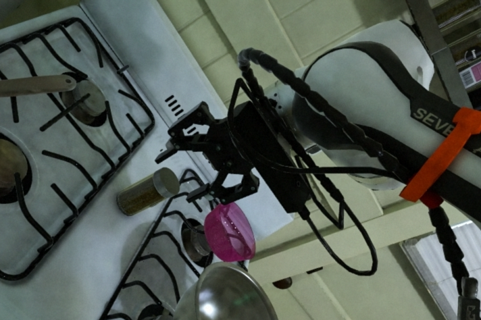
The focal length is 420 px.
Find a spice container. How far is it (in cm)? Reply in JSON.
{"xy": [150, 196], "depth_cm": 60.7}
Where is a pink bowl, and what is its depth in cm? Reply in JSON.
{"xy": [230, 221], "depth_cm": 82.9}
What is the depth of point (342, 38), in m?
0.778
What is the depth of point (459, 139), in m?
0.297
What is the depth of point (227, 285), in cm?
65.6
